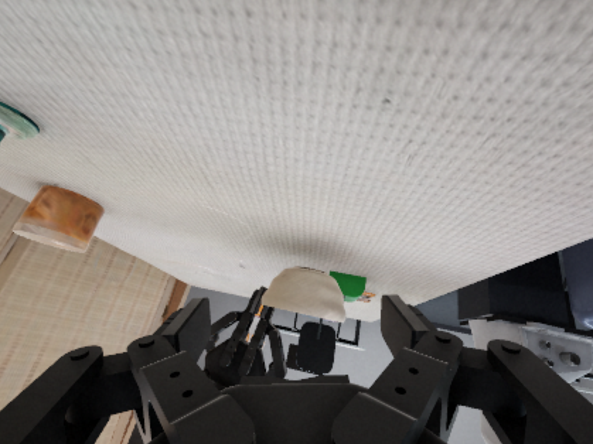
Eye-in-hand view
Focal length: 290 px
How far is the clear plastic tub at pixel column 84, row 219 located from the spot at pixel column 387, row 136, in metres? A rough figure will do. 0.41 metres or so.
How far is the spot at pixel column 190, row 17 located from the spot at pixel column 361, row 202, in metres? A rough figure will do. 0.18 metres or so.
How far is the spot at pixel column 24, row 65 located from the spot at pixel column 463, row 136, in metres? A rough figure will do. 0.27 metres or so.
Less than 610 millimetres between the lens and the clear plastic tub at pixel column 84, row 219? Yes
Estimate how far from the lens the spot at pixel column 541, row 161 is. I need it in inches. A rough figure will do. Somewhere near 7 inches.
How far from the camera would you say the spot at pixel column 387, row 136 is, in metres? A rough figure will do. The camera is 0.18 metres from the spot at pixel column 387, row 136.
